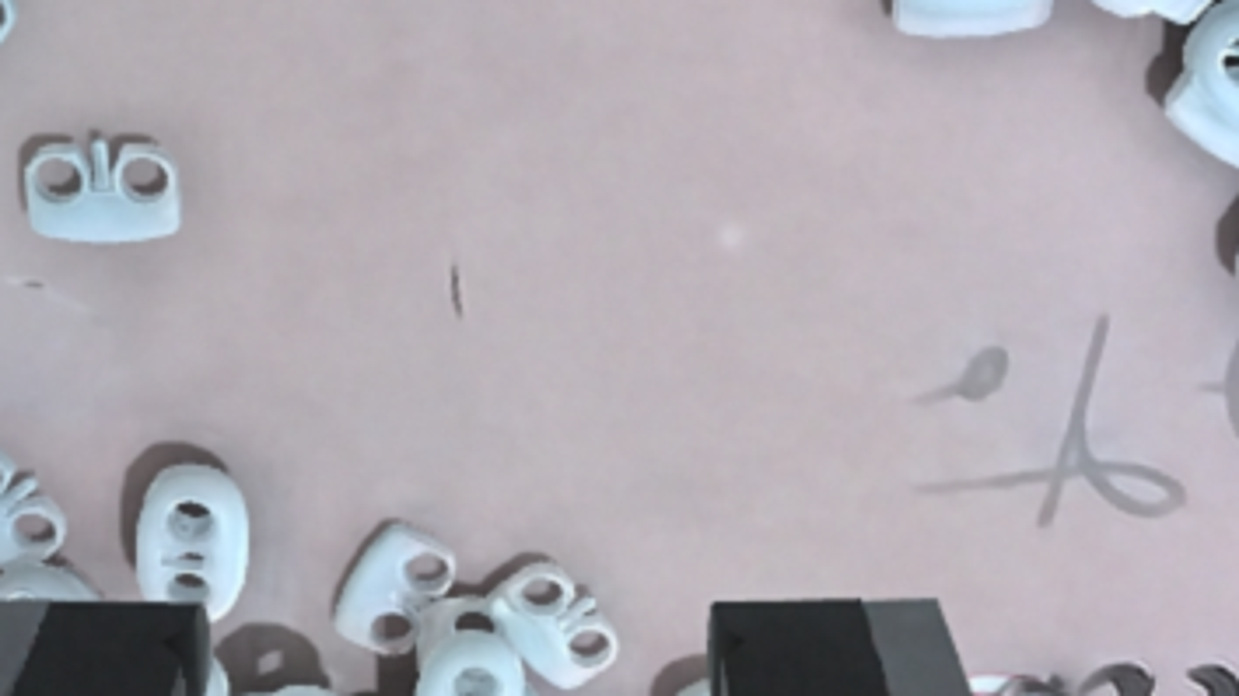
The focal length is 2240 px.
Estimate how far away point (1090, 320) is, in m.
0.28
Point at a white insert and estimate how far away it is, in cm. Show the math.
Position in the image: (113, 201)
Opposite edges: (25, 190), (178, 190)
Apparent size = 178 - 25 = 153 px
Real size ≈ 1.8 cm
Depth = focal length × real size / apparent size = 2240 × 1.8 / 153 = 26.4 cm
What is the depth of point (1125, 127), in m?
0.27
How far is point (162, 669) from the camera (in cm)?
13.4
